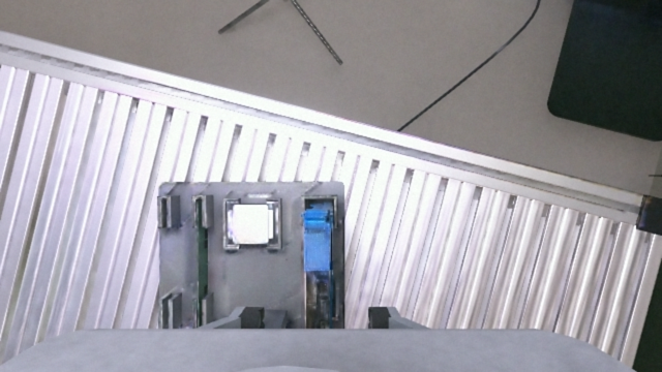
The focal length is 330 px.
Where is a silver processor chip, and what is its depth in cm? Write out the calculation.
Pixel: (242, 226)
Endpoints: (226, 224), (274, 224)
Apparent size = 274 - 226 = 48 px
Real size: about 5.2 cm
Distance from the camera = focal length * real size / apparent size = 330 * 5.2 / 48 = 35.8 cm
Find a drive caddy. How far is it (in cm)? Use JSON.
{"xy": [312, 271], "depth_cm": 22.2}
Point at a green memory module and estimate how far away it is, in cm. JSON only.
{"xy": [204, 255], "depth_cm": 35.6}
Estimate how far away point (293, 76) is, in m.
1.186
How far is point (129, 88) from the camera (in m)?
0.370
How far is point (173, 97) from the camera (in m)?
0.370
